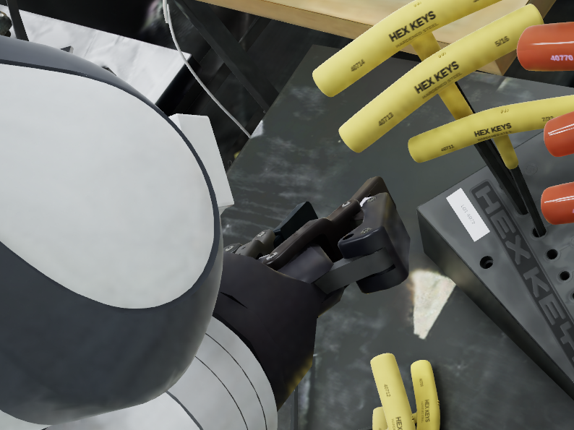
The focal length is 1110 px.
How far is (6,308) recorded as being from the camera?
25.7 centimetres

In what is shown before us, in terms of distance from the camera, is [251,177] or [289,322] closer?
[289,322]

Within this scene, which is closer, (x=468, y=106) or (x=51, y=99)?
(x=51, y=99)

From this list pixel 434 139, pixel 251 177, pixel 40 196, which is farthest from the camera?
pixel 251 177

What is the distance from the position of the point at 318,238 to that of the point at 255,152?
0.441m

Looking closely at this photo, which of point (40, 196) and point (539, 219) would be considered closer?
point (40, 196)

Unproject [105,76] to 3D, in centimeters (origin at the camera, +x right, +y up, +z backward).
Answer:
(-4.9, 3.7, -30.0)

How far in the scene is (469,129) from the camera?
0.631 meters

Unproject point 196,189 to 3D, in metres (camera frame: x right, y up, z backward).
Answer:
(-0.024, 0.007, -0.298)

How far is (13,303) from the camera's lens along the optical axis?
25.8 centimetres

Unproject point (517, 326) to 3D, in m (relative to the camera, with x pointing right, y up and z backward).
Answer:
(0.146, -0.071, -0.695)

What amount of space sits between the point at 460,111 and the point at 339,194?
0.796 ft

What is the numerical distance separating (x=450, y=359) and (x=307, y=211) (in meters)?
0.195

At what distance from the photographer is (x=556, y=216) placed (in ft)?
1.519

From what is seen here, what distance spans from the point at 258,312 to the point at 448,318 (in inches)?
13.14

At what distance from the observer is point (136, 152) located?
28.5 centimetres

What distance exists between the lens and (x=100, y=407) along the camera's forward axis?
28.0 cm

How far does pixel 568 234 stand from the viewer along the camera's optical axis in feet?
2.308

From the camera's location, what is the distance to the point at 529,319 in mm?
691

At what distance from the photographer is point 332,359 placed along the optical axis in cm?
78.8

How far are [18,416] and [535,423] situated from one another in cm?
45.7

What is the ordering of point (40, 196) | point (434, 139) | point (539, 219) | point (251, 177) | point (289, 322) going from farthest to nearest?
point (251, 177), point (539, 219), point (434, 139), point (289, 322), point (40, 196)

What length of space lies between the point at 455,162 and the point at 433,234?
9.7 cm
